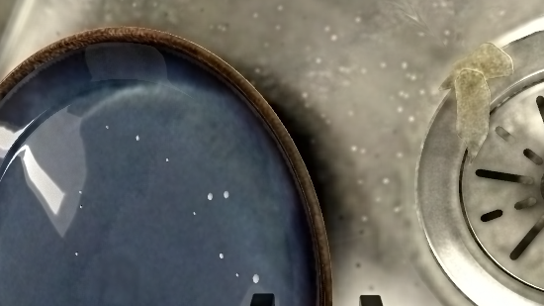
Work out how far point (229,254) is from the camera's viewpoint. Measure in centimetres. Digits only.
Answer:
19.4
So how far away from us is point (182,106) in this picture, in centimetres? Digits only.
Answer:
21.3
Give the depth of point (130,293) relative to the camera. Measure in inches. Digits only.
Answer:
8.4
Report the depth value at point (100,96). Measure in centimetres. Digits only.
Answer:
23.4
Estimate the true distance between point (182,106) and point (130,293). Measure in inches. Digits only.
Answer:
3.5
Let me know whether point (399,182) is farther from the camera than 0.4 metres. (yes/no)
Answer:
No.
